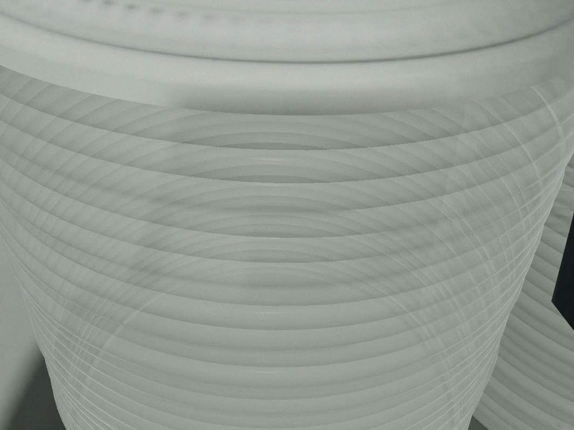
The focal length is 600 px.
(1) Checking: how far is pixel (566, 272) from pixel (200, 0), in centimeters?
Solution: 5.9
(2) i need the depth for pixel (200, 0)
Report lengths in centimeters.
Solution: 6.0
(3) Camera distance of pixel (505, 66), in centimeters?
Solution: 5.8
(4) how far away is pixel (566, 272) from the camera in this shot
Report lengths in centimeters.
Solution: 8.1
